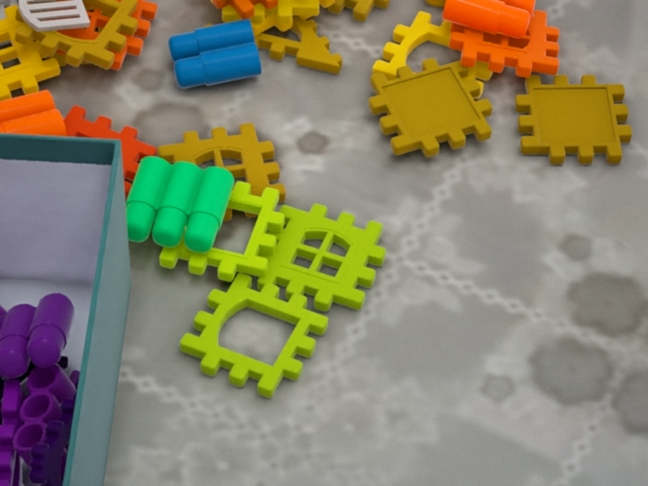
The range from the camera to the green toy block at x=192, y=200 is 38.2in.
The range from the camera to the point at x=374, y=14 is 42.8in.
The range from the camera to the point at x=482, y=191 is 39.9in.
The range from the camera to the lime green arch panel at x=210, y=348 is 37.0in.
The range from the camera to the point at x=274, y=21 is 42.0in.
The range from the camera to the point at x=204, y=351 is 36.9in.
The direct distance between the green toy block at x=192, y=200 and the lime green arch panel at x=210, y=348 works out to 2.9in.
